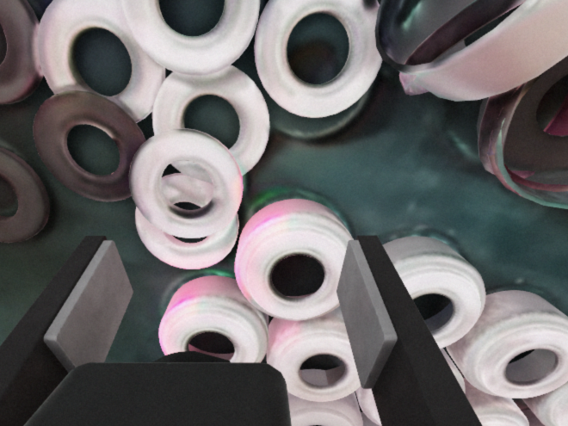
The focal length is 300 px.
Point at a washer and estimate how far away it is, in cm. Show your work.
Position in the image: (169, 214)
Endpoints: (129, 183), (242, 183)
Size in the image = 242 - 129 = 113 px
Physical size ≈ 5.8 cm
Depth = focal length · physical size / size in the image = 300 · 5.8 / 113 = 15.4 cm
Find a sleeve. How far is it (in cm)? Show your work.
Position in the image: (533, 328)
Endpoints: (485, 392), (553, 305)
Size in the image = √((553 - 485)² + (392 - 305)²) = 110 px
Physical size ≈ 6.7 cm
Depth = focal length · physical size / size in the image = 300 · 6.7 / 110 = 18.3 cm
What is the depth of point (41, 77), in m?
0.146
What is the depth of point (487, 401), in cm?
20.2
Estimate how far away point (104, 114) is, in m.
0.145
